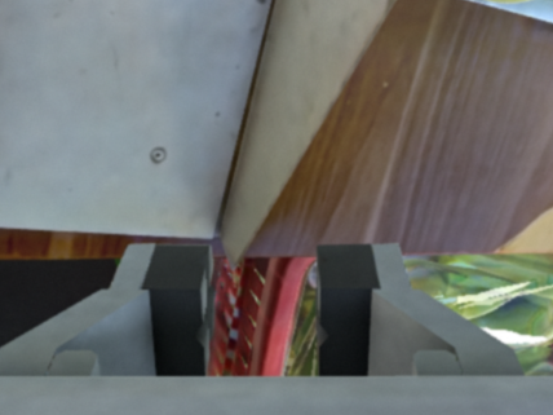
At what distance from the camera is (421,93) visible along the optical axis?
0.401m

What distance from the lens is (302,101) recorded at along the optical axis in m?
0.315

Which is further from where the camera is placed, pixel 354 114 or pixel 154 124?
pixel 354 114

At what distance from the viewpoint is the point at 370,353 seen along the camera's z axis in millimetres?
122

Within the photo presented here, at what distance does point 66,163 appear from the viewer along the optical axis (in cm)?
34.6

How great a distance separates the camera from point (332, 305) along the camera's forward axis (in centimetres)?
11.9

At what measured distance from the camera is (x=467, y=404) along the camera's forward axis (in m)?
0.080

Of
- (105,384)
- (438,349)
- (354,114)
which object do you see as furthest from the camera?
(354,114)

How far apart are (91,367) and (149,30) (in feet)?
0.835

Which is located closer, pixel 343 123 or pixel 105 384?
pixel 105 384

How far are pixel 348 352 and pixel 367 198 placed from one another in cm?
30.1

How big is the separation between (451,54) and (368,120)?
57 millimetres

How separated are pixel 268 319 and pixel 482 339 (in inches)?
15.77

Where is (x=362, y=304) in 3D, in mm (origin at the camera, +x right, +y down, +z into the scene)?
(14, 15, 119)

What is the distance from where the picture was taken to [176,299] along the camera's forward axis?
0.391ft

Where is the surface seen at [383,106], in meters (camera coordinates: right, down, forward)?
(0.057, -0.054, 0.396)

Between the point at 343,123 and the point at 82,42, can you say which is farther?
the point at 343,123

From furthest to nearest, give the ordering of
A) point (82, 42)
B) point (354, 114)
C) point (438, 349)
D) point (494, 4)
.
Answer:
1. point (354, 114)
2. point (82, 42)
3. point (494, 4)
4. point (438, 349)

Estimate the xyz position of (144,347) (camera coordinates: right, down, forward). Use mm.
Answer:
(-21, 22, 120)

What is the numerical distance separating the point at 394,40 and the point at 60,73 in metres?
0.167

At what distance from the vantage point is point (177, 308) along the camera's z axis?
120mm

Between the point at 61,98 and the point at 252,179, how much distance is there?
0.313ft

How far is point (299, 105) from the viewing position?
31.9cm
